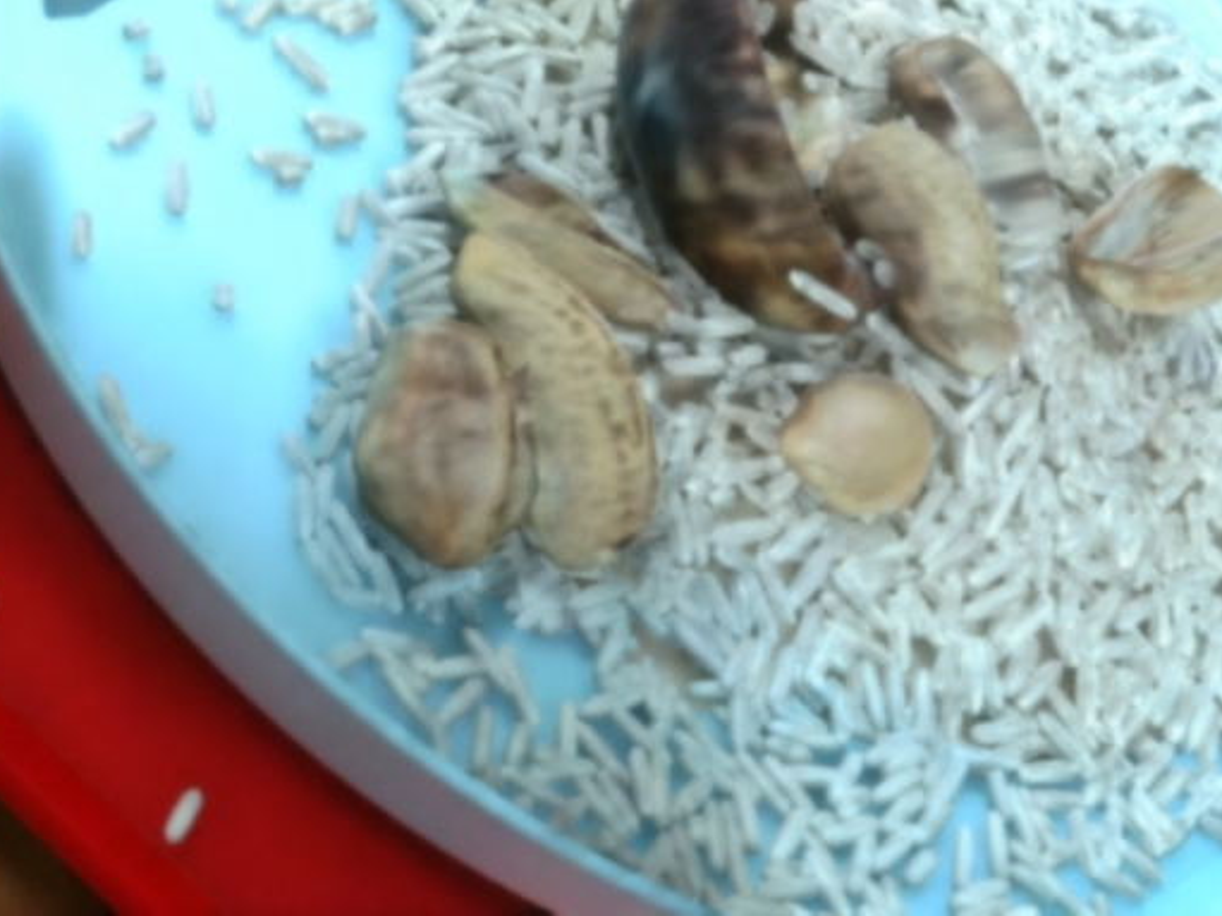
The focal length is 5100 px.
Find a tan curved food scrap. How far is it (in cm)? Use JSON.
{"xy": [886, 194], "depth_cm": 49.3}
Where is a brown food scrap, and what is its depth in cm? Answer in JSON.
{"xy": [709, 41], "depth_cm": 48.5}
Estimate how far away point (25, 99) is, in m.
0.48
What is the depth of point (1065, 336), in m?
0.50
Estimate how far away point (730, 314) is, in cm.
48.6
